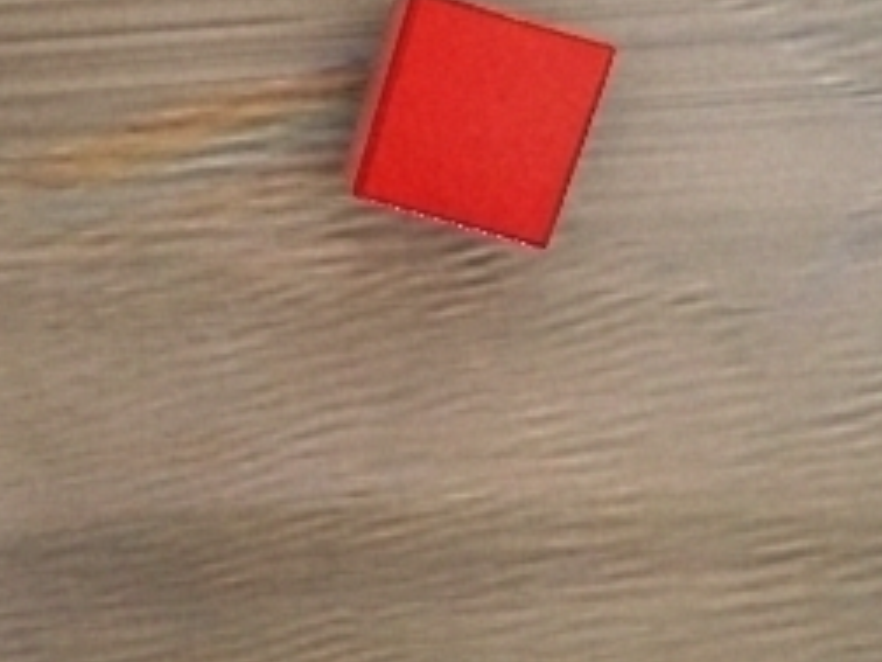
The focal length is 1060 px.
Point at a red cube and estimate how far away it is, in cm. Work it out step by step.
Pixel: (512, 152)
Endpoints: (367, 88), (580, 149)
Size in the image = sqrt((580 - 367)^2 + (149 - 88)^2) = 222 px
Actual size: about 3.2 cm
Depth = focal length * actual size / size in the image = 1060 * 3.2 / 222 = 15.3 cm
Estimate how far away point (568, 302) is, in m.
0.184
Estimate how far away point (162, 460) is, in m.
0.192
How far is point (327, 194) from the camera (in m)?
0.179
